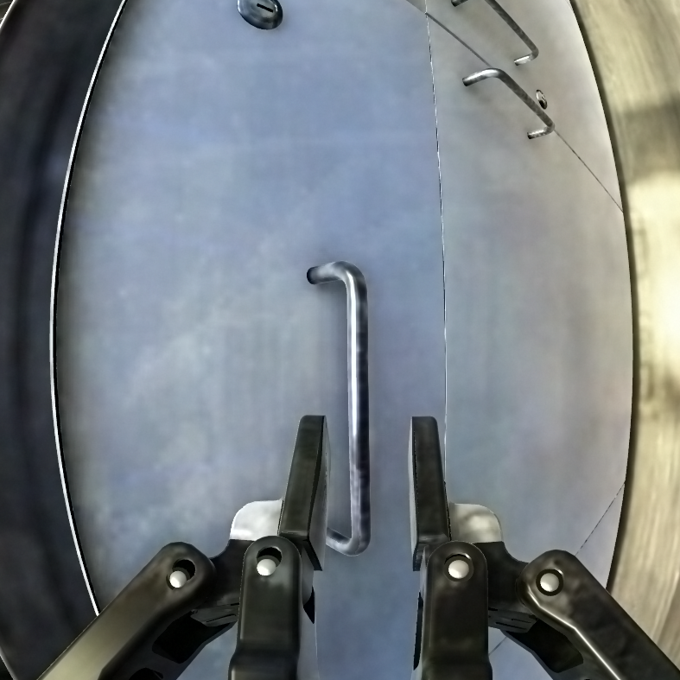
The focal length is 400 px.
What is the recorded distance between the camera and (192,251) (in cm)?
11.9

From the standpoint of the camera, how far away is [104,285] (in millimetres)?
102

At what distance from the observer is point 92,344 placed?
0.100m

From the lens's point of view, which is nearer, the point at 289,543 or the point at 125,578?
the point at 289,543

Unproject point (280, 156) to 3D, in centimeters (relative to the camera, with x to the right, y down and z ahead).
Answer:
(-2.3, -6.8, 13.9)

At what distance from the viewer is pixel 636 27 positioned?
516 mm

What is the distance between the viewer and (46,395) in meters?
0.084

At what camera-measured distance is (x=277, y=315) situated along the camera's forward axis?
140 millimetres

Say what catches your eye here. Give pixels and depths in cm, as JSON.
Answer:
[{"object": "cupboard door", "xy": [553, 313], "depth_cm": 30.0}]

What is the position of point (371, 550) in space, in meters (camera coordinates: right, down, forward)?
(0.013, 0.097, 0.168)

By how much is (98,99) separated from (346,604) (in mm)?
217

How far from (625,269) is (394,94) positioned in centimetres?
56.0

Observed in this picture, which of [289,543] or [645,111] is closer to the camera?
[289,543]

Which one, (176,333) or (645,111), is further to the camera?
(645,111)

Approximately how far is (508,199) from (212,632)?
28.6cm

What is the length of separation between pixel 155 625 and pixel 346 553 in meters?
0.085

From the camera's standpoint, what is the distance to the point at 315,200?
0.149m

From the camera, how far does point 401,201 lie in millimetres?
180
